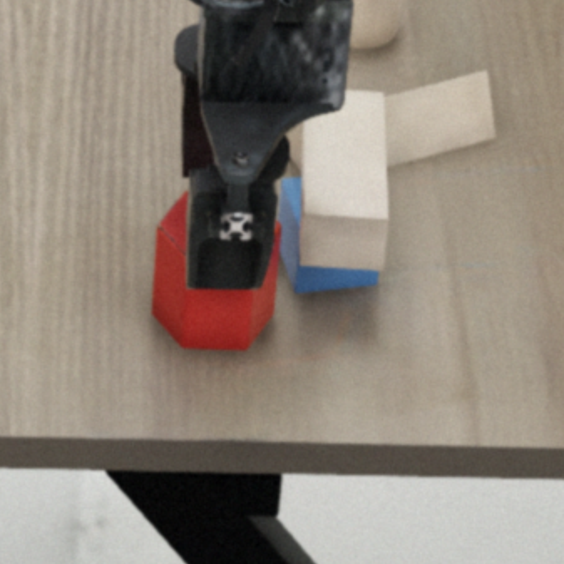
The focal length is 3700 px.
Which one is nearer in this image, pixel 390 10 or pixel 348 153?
pixel 348 153

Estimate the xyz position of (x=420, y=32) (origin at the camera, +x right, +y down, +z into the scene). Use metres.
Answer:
(0.053, -0.095, 1.401)

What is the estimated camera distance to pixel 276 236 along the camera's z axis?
124.6 cm

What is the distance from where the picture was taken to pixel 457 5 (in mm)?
1415

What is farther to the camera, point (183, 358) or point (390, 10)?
point (390, 10)

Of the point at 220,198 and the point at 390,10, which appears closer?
the point at 220,198

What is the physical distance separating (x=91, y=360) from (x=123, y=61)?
0.165 metres

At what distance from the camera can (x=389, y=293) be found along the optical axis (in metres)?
1.287

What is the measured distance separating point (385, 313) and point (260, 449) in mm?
80

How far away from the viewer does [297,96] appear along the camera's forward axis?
1.191 metres

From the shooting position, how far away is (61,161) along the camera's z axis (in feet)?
4.360

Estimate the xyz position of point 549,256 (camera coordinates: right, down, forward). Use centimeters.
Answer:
(9.5, -0.9, 130.8)

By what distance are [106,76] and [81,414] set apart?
18.2 cm

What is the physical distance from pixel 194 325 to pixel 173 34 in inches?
6.94

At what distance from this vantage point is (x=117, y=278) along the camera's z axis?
1283 mm

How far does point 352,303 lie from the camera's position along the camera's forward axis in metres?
1.282

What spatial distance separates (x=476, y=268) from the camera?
1300mm

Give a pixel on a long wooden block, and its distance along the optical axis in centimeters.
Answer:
(333, 151), 127.9 centimeters
